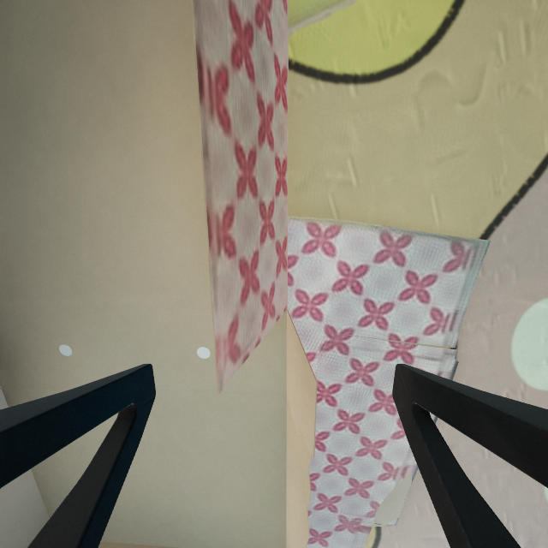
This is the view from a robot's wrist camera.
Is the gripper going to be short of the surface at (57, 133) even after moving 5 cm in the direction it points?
yes
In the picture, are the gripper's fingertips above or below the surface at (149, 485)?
above
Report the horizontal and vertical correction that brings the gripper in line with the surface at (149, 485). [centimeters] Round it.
9 cm to the left, 14 cm down
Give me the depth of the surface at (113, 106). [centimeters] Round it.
about 14 cm
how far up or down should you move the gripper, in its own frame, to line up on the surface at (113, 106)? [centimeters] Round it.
11 cm up
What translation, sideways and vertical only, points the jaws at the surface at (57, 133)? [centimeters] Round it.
11 cm to the left, 10 cm up
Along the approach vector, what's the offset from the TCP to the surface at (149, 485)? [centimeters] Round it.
about 7 cm
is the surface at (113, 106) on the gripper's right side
no
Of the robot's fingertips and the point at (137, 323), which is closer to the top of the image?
the point at (137, 323)
